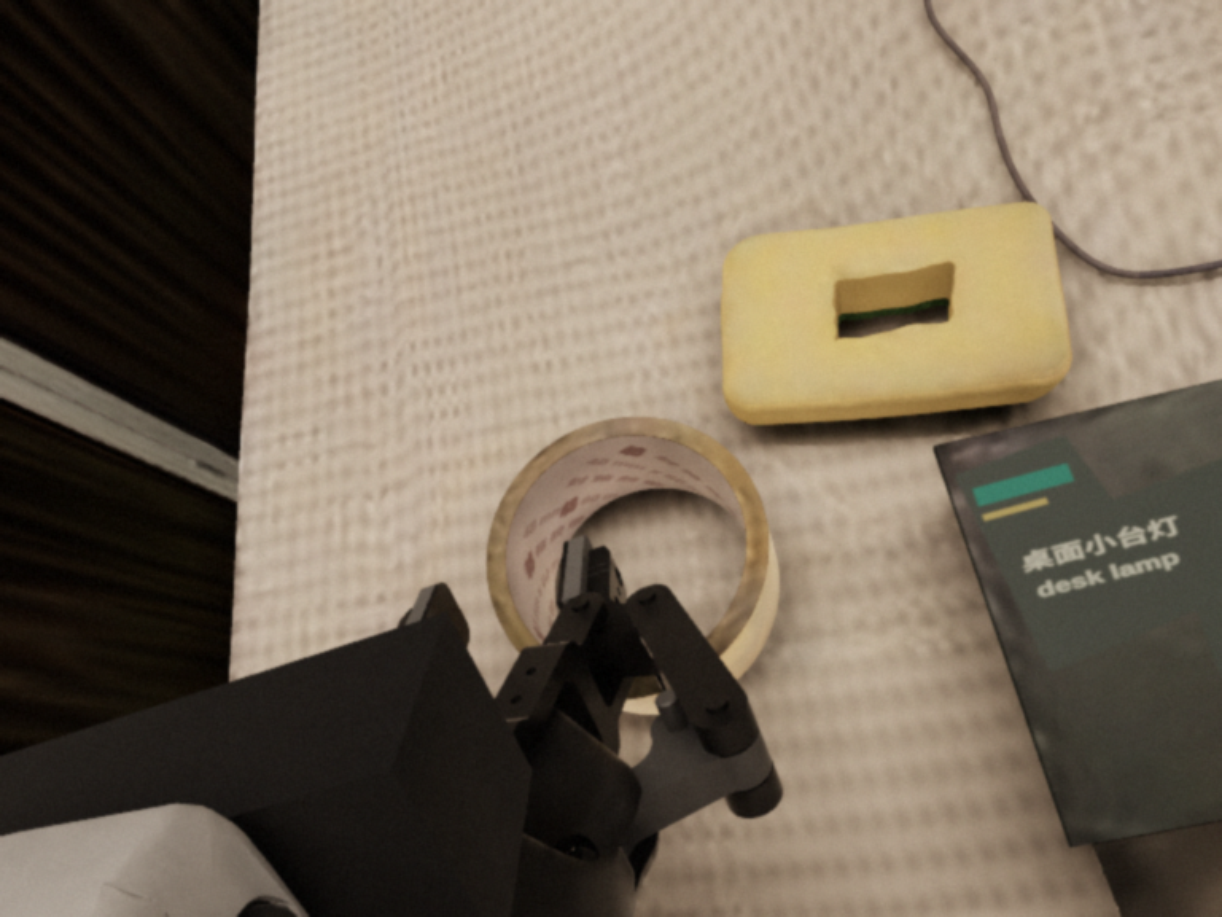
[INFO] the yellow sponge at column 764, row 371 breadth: 7.1 cm
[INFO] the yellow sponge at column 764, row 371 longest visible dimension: 11.2 cm
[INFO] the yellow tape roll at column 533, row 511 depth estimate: 29.2 cm
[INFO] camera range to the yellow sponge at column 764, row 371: 30.0 cm
